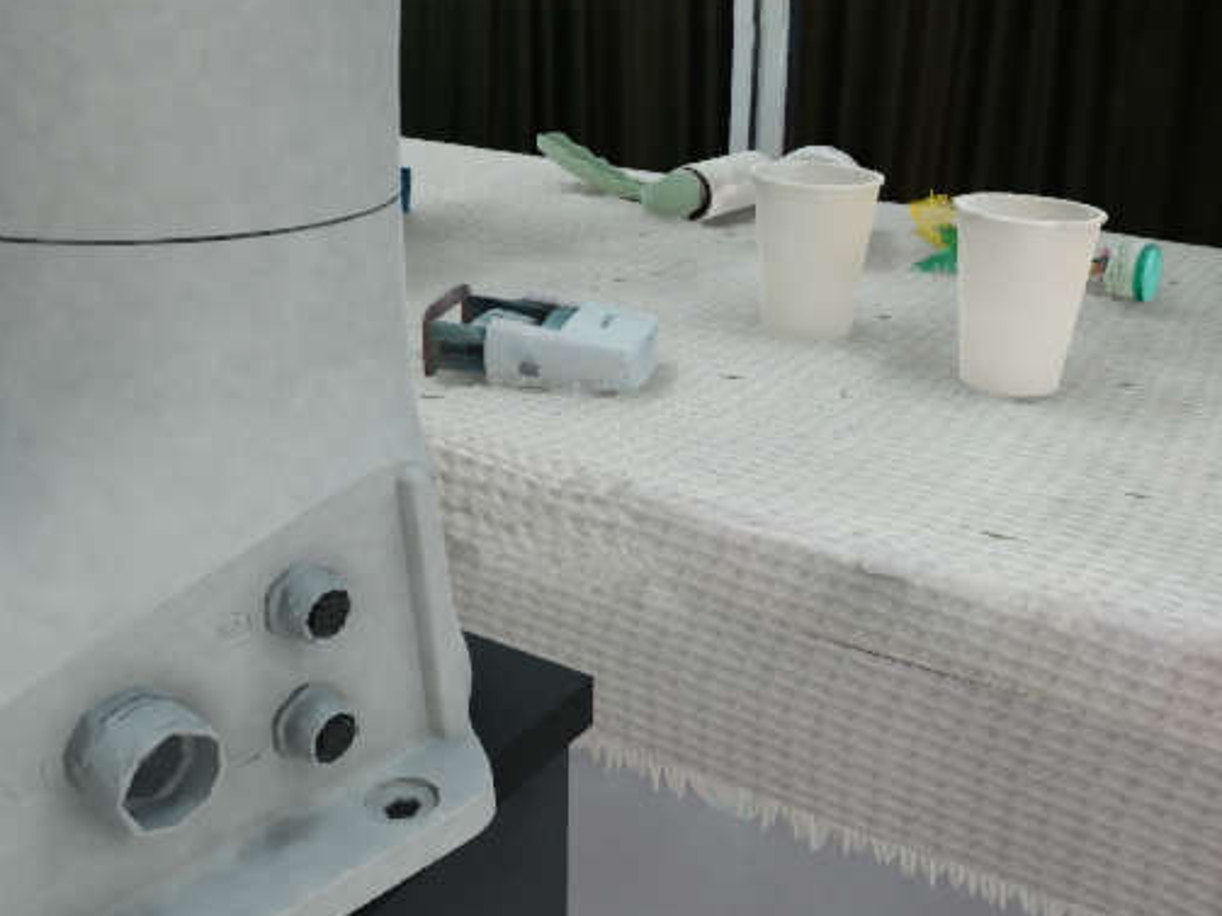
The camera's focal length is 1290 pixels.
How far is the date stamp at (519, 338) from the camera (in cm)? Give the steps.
Real span ~ 11.3 cm
Edges: (422, 328), (655, 352)
Apparent span = sqrt((655 - 422)**2 + (352 - 328)**2) = 234 px
Depth = focal length * real span / apparent span = 1290 * 11.3 / 234 = 62.3 cm
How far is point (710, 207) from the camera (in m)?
0.98
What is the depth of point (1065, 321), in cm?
63.1
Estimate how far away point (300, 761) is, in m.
0.29
